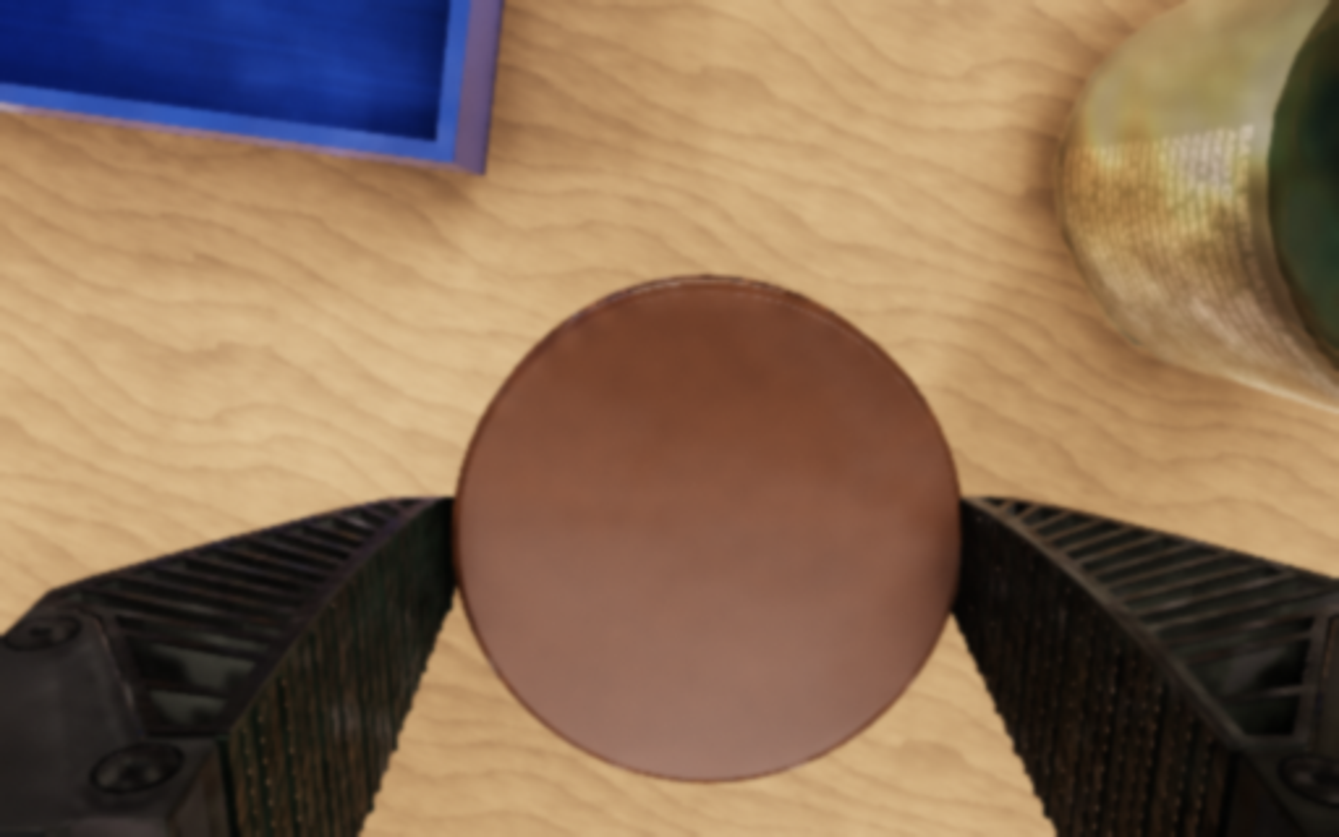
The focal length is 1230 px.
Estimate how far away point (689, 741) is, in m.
0.146
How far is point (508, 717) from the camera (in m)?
0.240
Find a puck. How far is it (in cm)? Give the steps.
Location: (720, 490)
Edges: (528, 711), (886, 353)
Apparent size = √((886 − 528)² + (711 − 353)²) = 506 px
Physical size ≈ 5.9 cm
Distance = focal length × physical size ÷ apparent size = 1230 × 5.9 ÷ 506 = 14.3 cm
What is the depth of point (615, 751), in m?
0.146
